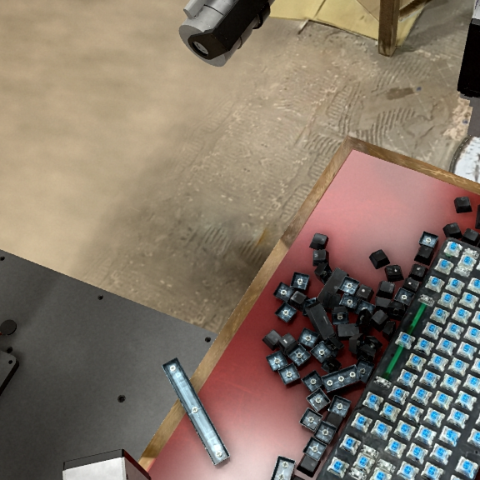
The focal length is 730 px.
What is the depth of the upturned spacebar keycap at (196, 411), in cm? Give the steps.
Actual size ≈ 11.8 cm
Edges: (169, 360), (222, 461)
Size in the image = √((222 − 169)² + (461 − 360)²) = 114 px
Distance from the camera = focal length × actual size ÷ size in the image = 730 × 11.8 ÷ 114 = 75.6 cm
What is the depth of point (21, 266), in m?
1.300
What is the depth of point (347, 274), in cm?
79.2
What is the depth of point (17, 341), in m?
1.226
